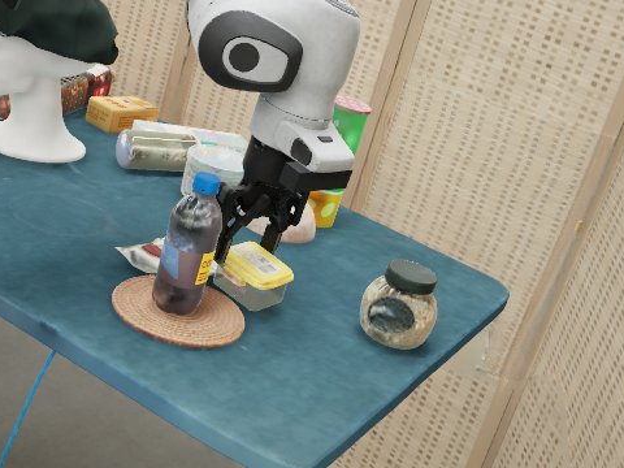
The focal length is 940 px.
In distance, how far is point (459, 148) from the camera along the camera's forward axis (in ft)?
5.662

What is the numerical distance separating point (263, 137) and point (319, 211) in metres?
0.406

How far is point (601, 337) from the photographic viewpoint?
1489mm

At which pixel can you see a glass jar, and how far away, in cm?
(390, 321), 114.6 cm

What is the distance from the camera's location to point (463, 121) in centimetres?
171.4

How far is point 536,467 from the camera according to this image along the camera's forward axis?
62.76 inches

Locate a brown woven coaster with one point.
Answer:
(200, 326)

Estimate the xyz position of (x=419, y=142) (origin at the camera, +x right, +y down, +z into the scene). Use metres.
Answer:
(0.201, -0.172, 1.771)

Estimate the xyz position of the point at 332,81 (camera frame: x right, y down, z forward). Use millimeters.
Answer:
(22, -169, 1041)

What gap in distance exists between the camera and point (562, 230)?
1624 millimetres

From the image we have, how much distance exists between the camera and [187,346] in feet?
3.376

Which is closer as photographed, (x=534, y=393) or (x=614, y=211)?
(x=614, y=211)

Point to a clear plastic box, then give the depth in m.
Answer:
(258,303), 1.129 m

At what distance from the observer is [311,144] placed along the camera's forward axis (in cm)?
104.1

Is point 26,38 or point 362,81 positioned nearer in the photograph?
point 26,38

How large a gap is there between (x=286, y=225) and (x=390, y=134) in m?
0.669

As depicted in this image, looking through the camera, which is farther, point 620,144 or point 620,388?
point 620,144

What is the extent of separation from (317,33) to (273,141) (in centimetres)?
13.3

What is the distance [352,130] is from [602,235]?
45.8 cm

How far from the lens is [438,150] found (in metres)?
1.750
